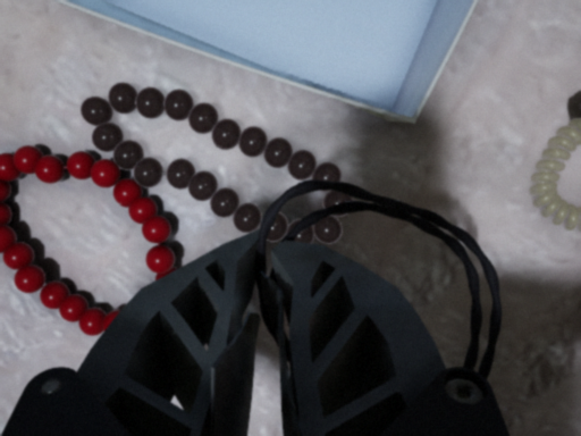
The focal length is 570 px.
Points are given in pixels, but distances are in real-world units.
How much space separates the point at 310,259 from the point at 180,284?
2.8cm

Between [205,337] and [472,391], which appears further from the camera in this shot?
[205,337]

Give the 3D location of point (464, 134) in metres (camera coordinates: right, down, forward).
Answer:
(0.060, -0.029, 0.196)

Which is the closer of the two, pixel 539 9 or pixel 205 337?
pixel 205 337

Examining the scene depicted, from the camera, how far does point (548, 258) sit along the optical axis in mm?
197

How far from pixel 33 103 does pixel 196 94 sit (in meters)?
0.057

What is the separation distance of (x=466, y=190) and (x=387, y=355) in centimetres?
11.8

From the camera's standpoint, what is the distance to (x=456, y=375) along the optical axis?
0.079 metres

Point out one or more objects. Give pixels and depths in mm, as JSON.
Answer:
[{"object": "black hair tie", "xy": [402, 210], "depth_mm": 135}, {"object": "red bead bracelet", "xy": [44, 172], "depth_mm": 189}, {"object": "spiral hair tie", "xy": [550, 194], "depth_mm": 189}, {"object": "dark brown bead bracelet", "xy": [230, 135], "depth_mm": 186}]

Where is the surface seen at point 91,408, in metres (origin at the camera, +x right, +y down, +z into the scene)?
(-0.026, 0.024, 0.073)

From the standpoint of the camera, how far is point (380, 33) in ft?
0.627

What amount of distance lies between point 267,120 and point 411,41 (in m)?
0.055

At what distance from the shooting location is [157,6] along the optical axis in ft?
0.627

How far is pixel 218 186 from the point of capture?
19.9 cm

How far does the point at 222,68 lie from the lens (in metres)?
0.196

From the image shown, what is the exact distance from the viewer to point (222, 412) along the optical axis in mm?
85

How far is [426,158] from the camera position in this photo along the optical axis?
0.197 meters

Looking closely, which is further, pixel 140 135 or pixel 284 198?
pixel 140 135
